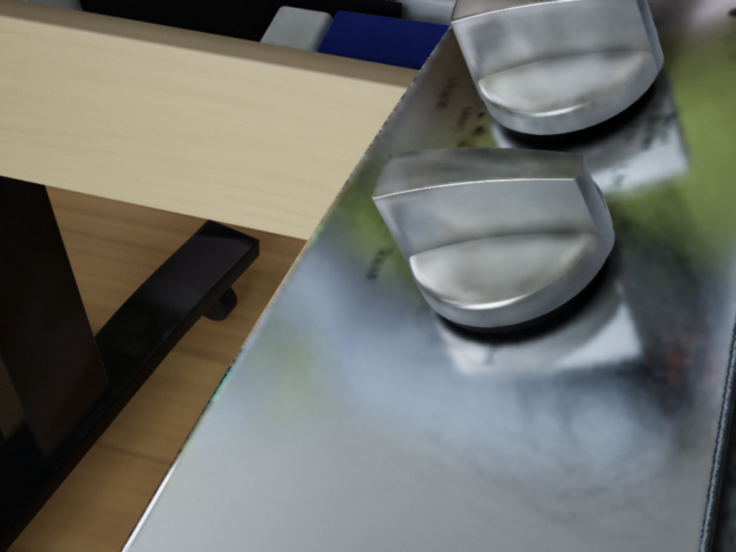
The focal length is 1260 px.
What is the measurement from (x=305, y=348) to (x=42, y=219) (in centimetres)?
76.2

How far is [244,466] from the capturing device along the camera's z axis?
0.31 m

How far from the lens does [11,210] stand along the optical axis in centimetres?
100.3

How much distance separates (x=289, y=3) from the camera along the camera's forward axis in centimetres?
61.0

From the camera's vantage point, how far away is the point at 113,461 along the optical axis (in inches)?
53.58

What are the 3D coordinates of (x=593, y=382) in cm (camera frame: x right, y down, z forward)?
(5.1, 2.4, 28.4)

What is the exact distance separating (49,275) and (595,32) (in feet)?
2.70

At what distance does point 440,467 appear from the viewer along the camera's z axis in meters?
0.28

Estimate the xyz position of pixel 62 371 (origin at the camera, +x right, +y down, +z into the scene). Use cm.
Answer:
(-28.2, 8.9, 116.4)

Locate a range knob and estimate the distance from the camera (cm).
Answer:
(448, 206), 30.1 cm

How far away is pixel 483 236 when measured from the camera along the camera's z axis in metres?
0.31

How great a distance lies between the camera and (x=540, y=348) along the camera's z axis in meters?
0.30

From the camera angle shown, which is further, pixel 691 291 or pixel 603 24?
pixel 603 24

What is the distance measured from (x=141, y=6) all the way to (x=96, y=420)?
26.70 inches

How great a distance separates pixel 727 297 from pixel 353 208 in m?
0.12

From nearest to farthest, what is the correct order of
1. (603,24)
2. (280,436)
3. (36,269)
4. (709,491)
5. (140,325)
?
(709,491)
(280,436)
(603,24)
(36,269)
(140,325)

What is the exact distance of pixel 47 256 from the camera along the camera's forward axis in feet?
3.51
